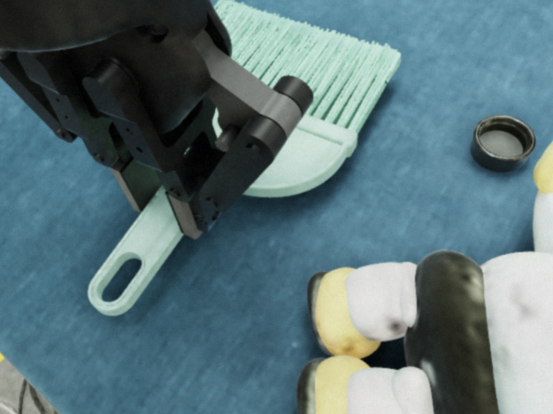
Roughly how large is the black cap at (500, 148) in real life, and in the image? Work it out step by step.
True size ≈ 2.9 cm
Edge pixels: (493, 171), (511, 116)
Size in the image = √((511 − 493)² + (171 − 116)²) = 58 px
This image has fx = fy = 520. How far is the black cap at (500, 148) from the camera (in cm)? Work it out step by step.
Distance from the camera = focal length × true size / size in the image = 520 × 2.9 / 58 = 26.0 cm
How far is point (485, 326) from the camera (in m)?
0.159
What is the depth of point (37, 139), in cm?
29.5
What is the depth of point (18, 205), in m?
0.273
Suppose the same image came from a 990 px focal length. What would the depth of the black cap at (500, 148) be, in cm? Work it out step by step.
Distance from the camera = focal length × true size / size in the image = 990 × 2.9 / 58 = 49.5 cm
